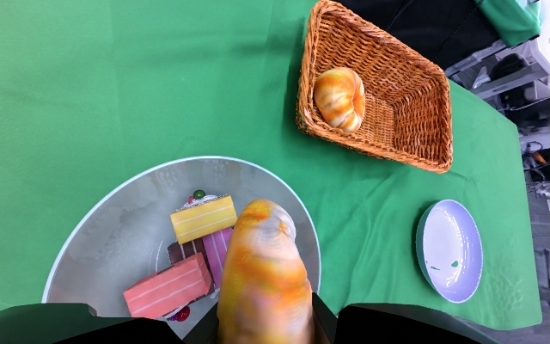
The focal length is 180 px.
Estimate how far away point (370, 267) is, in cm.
32.0
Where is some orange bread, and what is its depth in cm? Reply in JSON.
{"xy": [340, 83], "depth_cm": 26.9}
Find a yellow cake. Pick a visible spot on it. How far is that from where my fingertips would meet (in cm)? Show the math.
Where the fingertips would meet: pixel (267, 300), depth ≈ 10.6 cm
Yellow cake: pixel (183, 220), depth ≈ 18.8 cm
Ahead = object depth − fingertip depth = 18.8 − 10.6 = 8.2 cm
Right of the fingertips ≈ -9.0 cm
Down from the fingertips ≈ -2.5 cm
Straight-line distance = √(ahead² + right² + down²) = √(8.2² + (-9.0)² + (-2.5)²) = 12.4 cm
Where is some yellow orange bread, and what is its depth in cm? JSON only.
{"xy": [256, 302], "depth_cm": 7.8}
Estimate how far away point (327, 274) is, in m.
0.288
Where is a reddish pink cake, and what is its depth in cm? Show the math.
Pixel: (142, 302)
Opposite edges: (159, 270), (183, 320)
Size in pixels = √((183 − 159)² + (320 − 270)²) = 55 px
True size ≈ 5.0 cm
Depth = focal length × true size ÷ size in pixels = 180 × 5.0 ÷ 55 = 16.4 cm
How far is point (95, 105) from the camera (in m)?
0.213
